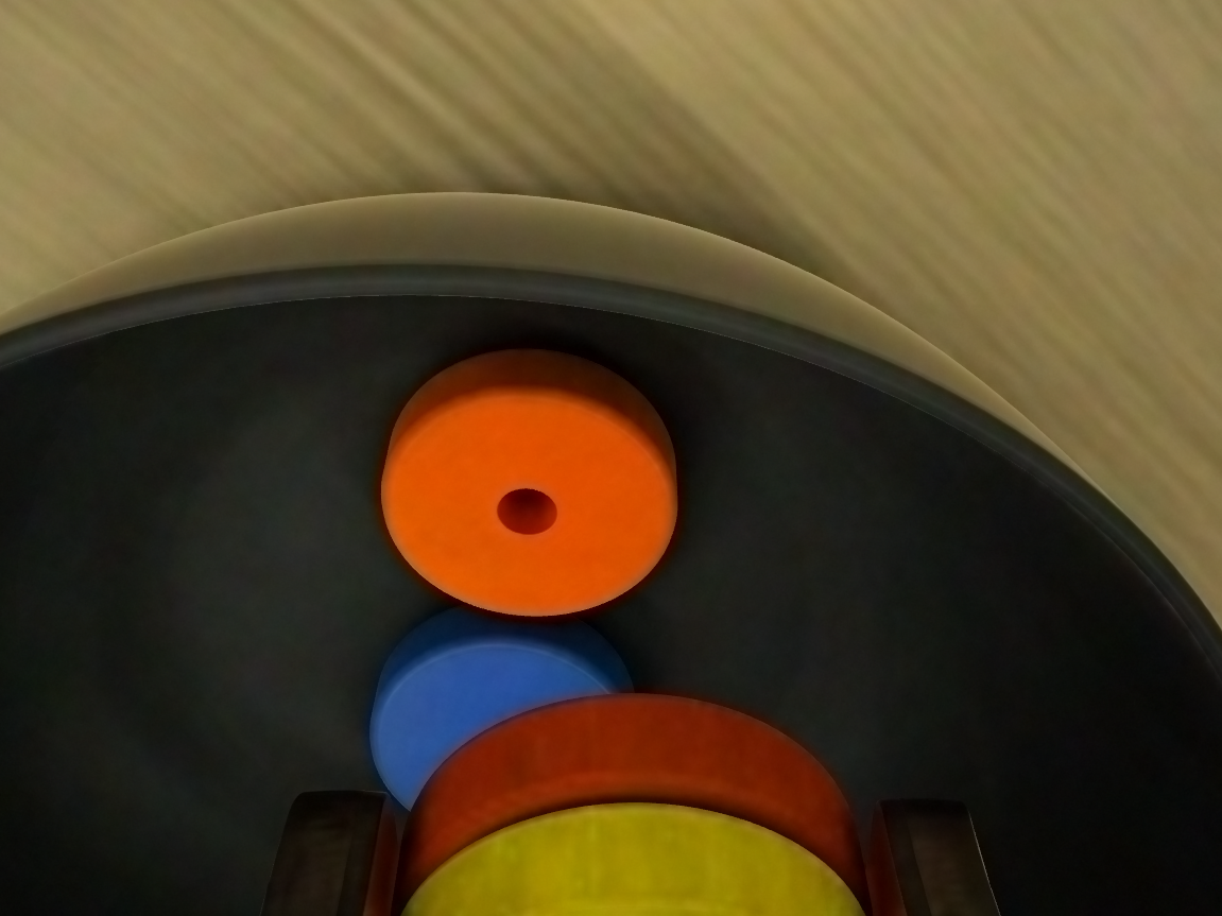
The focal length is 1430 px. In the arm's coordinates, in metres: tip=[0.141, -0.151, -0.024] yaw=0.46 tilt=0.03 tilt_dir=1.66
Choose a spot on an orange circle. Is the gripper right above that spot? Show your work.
Orange circle: at (520, 529)
Going straight down, the gripper lands at: (618, 445)
Offset right in the picture ~ -0.012 m
Offset up in the picture ~ -0.014 m
Picture right, in the arm's axes = (cos(yaw), sin(yaw)) = (cos(0.46), sin(0.46)) = (0.896, 0.444)
Picture up, in the arm's axes = (-sin(yaw), cos(yaw)) = (-0.444, 0.896)
Move = offset right * picture right + offset up * picture up = -0.012 * (0.896, 0.444) + (-0.014) * (-0.444, 0.896) = (-0.005, -0.018) m
New position = tip + move = (0.141, -0.151) + (-0.005, -0.018) = (0.136, -0.169) m
Distance to move = sqrt((-0.005)**2 + (-0.018)**2) = 0.019 m
Lined up (within 0.02 m)? 0.019 < 0.02, so yes
